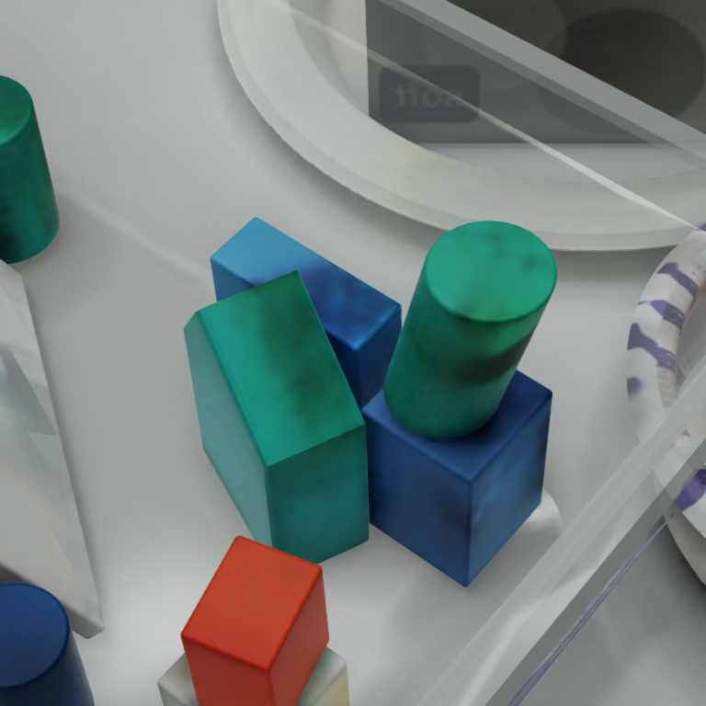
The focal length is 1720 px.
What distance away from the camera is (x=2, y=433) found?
0.417 metres

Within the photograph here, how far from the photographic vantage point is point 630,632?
16.28 inches

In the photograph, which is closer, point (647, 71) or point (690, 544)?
point (690, 544)

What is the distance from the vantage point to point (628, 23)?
0.474 m

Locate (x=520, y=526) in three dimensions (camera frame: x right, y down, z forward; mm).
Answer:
(42, 43, 429)

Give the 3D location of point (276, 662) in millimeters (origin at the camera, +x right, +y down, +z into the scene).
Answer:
(-15, 62, 342)

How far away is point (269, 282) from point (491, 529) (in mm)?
81

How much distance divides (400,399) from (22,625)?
96 millimetres

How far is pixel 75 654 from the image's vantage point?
37.8 centimetres

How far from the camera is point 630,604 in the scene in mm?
418

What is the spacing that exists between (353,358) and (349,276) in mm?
23

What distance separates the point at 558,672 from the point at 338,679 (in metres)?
0.061

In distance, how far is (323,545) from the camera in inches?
16.50

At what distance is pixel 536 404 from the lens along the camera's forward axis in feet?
1.290

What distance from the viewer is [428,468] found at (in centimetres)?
39.0

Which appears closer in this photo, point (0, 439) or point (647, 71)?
point (0, 439)
